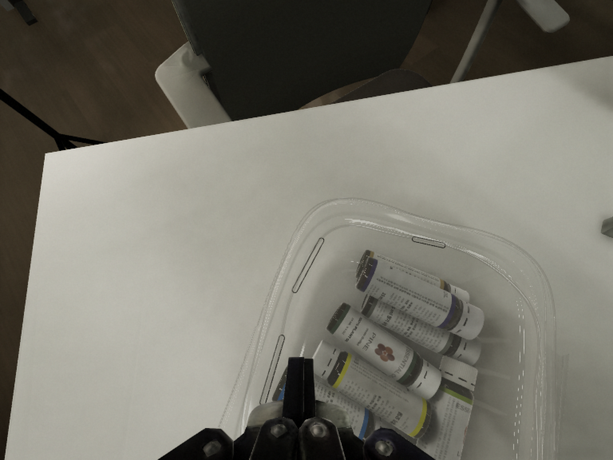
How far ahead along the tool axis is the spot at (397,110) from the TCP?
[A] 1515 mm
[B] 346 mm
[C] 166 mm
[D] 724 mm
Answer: C
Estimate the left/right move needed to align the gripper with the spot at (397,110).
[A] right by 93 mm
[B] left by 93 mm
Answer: A
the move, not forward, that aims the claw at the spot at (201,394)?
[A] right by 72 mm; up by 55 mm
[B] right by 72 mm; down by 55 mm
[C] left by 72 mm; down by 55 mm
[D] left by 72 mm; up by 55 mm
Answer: C
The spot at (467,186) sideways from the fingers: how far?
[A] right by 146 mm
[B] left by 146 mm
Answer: A
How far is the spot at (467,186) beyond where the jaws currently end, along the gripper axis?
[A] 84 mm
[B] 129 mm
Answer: B
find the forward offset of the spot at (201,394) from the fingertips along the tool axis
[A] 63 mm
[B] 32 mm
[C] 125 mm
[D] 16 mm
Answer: A
